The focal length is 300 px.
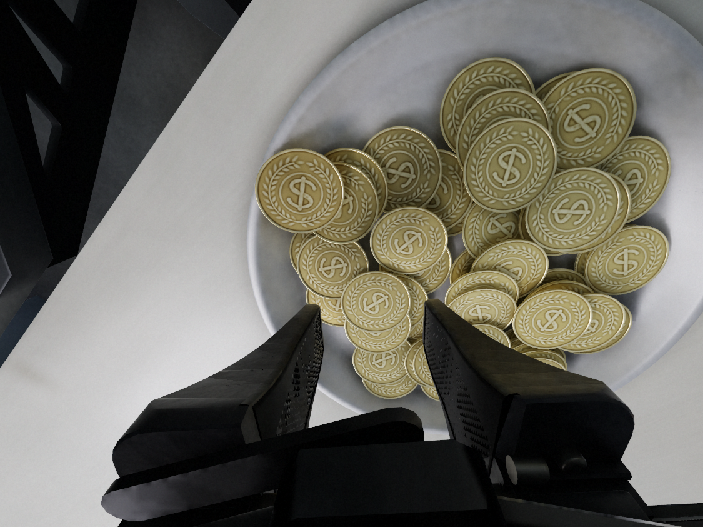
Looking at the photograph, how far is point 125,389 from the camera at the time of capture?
203 mm

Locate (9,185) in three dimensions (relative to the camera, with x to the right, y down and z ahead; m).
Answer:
(-0.144, -0.033, 0.137)

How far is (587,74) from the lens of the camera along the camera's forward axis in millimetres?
99

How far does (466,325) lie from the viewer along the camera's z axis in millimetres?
91

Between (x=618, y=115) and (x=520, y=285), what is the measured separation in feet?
0.239

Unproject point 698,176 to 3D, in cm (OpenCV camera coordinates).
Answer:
(13.3, -3.3, 10.4)

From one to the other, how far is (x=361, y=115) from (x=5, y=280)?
0.176 meters

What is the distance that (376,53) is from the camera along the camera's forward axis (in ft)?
0.317

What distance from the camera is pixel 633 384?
16.0cm

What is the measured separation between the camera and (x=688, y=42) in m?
0.083

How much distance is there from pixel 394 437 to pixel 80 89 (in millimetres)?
356

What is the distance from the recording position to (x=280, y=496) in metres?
0.027

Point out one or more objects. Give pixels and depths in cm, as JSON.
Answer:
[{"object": "dark gold coin", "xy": [418, 163], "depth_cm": 11.6}]

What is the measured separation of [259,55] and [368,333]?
128 millimetres

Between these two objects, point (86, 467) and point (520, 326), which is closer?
point (520, 326)

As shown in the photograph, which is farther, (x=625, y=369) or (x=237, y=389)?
(x=625, y=369)

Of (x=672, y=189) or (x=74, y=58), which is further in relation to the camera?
(x=74, y=58)

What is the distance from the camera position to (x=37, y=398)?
215 millimetres
